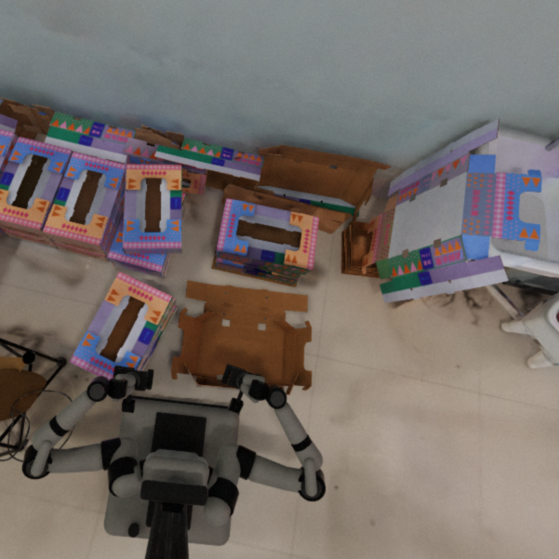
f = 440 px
### Depth to the colourful box at pixel x=150, y=224, please. Report lengths in metres. Answer in JSON.
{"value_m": 1.91}

### Depth to the large colourful cardboard at pixel x=426, y=217, please. Report lengths in metres. Answer in JSON.
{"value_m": 1.75}

### Depth to the flattened cardboard box at pixel x=199, y=342, please. Report lengths in metres. Answer in JSON.
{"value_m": 2.03}

### Depth to the surface at x=219, y=69, please. Report lengths in metres. Answer in JSON.
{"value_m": 1.58}

### Depth to the surface at x=336, y=179, please. Report lengths in metres. Answer in JSON.
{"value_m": 2.19}

